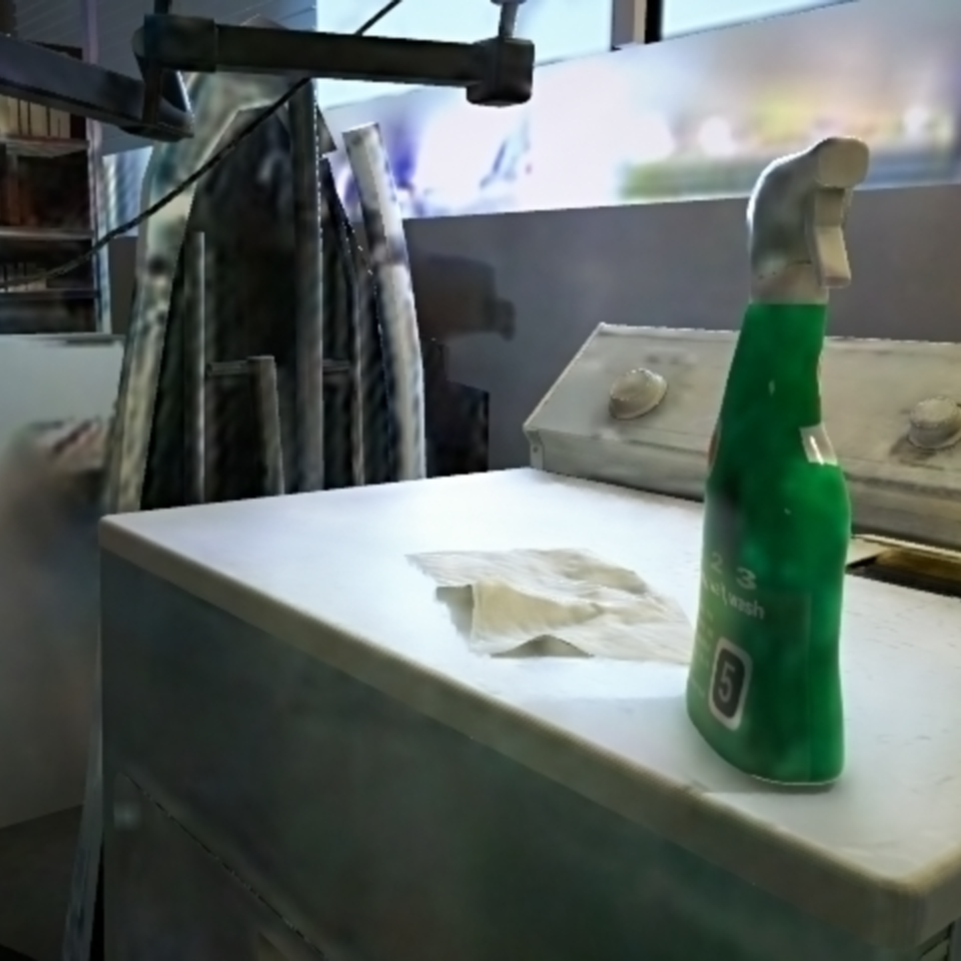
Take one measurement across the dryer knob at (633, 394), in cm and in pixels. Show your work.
True size ≈ 5.6 cm
Edge pixels: (611, 394), (664, 394)
Size in pixels = 664 - 611 = 53 px
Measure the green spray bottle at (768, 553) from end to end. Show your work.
True size ≈ 20.2 cm
Edge pixels: (763, 780), (775, 304)
Size in pixels = √((775 - 763)² + (780 - 304)²) = 476 px
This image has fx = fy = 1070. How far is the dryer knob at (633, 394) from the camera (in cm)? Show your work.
Distance = focal length · true size / size in pixels = 1070 · 5.6 / 53 = 113.1 cm
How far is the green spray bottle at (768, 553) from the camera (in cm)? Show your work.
Distance = focal length · true size / size in pixels = 1070 · 20.2 / 476 = 45.4 cm
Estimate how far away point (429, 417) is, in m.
1.797
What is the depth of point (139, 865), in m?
0.906
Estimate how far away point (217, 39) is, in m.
0.603
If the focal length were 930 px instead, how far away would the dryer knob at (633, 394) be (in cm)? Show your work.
Distance = focal length · true size / size in pixels = 930 · 5.6 / 53 = 98.3 cm
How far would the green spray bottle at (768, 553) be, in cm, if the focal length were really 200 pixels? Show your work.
Distance = focal length · true size / size in pixels = 200 · 20.2 / 476 = 8.5 cm
